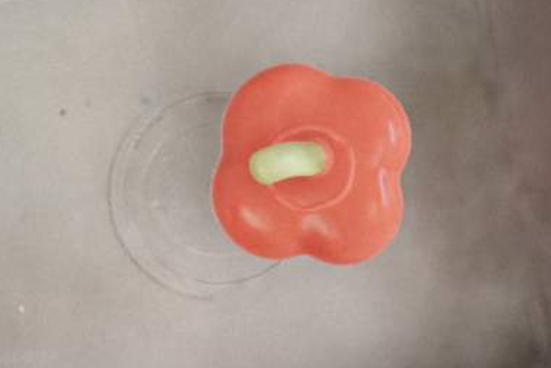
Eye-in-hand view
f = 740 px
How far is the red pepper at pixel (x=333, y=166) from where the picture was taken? 16.5 cm
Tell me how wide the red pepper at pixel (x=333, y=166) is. 4.1 cm
